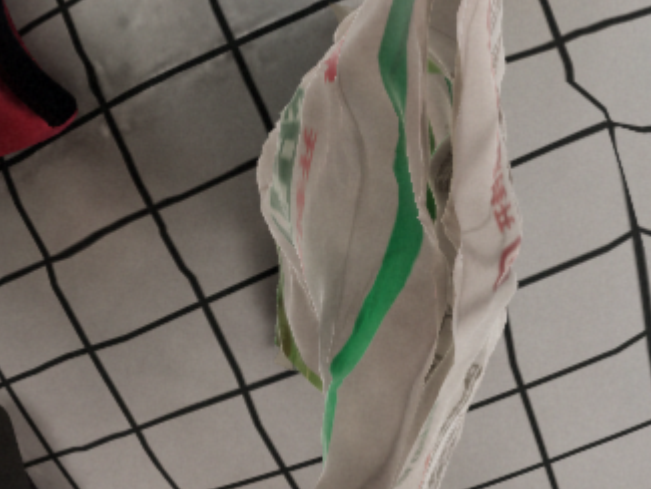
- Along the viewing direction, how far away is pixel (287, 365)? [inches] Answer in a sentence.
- The camera is 8.6 inches from pixel (287, 365).
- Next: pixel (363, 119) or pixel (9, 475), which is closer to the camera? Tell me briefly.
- Looks like pixel (9, 475).
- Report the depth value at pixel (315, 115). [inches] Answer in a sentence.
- It's roughly 3.9 inches from the lens.
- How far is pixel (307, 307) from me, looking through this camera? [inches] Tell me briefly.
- Close to 6.8 inches.
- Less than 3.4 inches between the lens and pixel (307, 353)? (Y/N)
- N.
